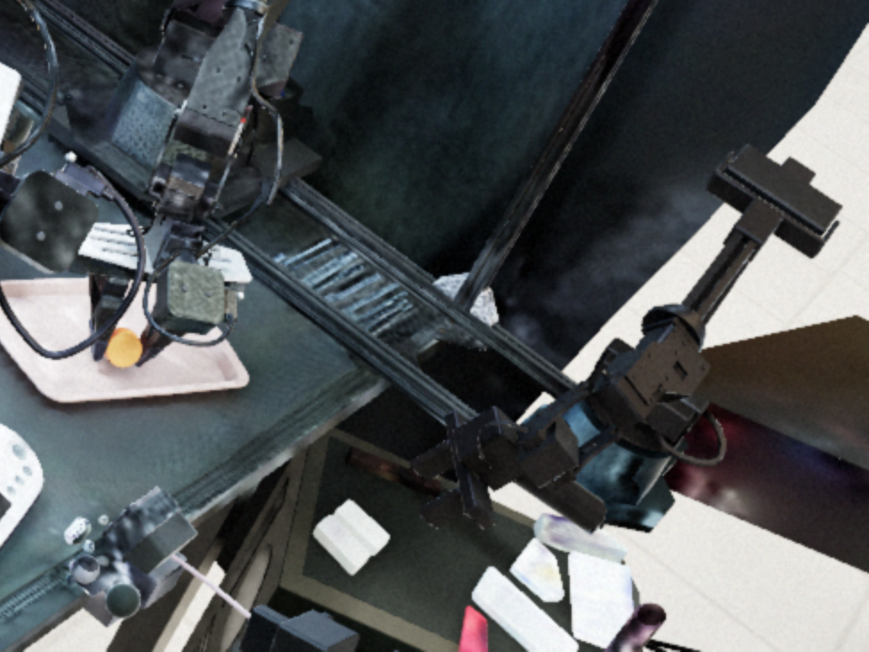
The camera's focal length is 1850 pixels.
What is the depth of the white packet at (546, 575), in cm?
188.2
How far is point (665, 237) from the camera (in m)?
1.84
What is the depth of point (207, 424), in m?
1.55
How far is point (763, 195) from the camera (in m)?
1.46
